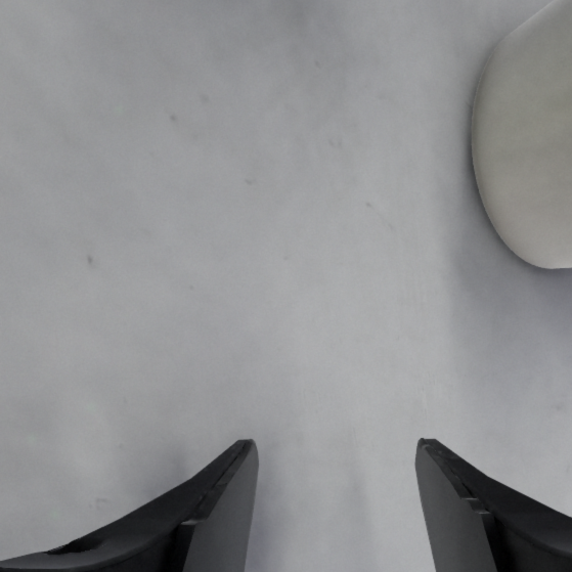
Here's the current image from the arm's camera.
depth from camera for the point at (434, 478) 11.0 cm
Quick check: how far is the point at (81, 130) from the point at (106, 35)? 4.0 cm
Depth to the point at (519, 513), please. 7.4 cm
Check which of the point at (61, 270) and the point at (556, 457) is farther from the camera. The point at (556, 457)
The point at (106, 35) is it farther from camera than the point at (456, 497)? Yes
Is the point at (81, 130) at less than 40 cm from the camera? Yes
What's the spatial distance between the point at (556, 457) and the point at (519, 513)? 30.9 cm
